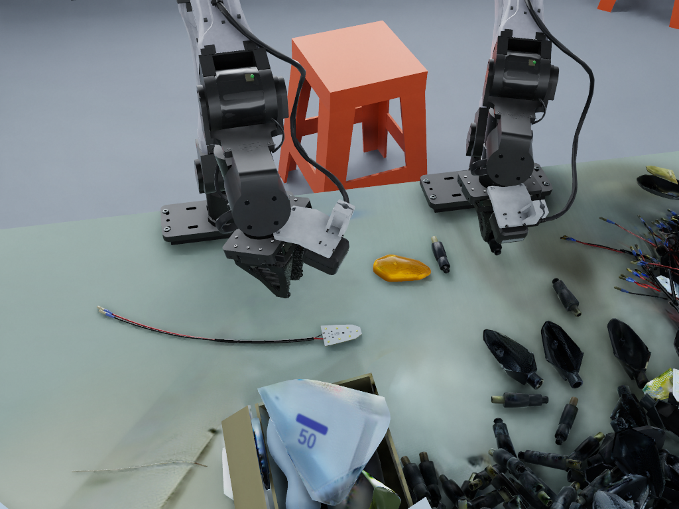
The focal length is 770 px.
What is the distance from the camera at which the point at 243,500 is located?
32.51 inches

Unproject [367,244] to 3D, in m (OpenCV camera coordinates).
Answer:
(0.041, -0.014, 1.137)

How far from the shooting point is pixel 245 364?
982mm

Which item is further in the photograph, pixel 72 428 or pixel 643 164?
pixel 643 164

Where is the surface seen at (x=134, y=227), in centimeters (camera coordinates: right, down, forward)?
(-30.5, -4.0, 115.0)

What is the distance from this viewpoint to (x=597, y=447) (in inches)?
35.43

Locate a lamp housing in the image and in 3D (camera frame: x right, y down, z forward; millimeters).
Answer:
[522,358], at (235, 134, 989)

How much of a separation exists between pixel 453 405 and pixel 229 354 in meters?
0.290

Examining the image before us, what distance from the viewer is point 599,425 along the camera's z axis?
36.76 inches

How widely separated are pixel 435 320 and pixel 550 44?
38.1cm

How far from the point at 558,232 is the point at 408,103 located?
88.2cm

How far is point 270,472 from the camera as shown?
788 mm

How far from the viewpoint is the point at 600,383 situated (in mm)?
977

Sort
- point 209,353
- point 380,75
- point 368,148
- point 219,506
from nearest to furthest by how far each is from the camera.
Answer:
point 219,506
point 209,353
point 380,75
point 368,148

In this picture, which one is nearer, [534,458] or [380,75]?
[534,458]

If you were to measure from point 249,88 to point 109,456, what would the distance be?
45.4cm

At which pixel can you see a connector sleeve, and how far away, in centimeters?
(520, 401), 93.7 centimeters

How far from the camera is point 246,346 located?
3.288 ft

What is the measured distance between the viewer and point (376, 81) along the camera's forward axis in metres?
1.877
